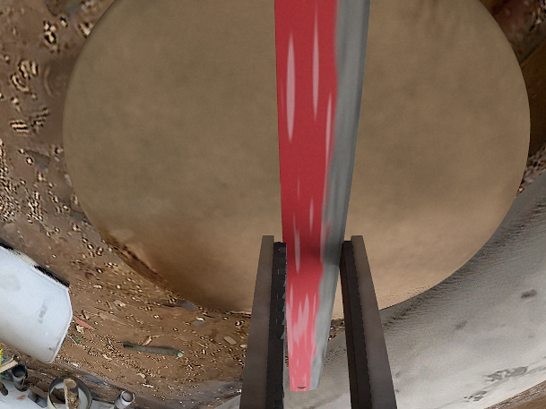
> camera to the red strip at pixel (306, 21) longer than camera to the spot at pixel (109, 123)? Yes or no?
No.
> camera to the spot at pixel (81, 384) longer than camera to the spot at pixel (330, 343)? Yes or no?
Yes.
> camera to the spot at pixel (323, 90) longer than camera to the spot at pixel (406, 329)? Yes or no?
No.
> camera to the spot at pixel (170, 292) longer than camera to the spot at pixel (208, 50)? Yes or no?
Yes.
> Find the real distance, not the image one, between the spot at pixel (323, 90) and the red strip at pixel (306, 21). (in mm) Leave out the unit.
16
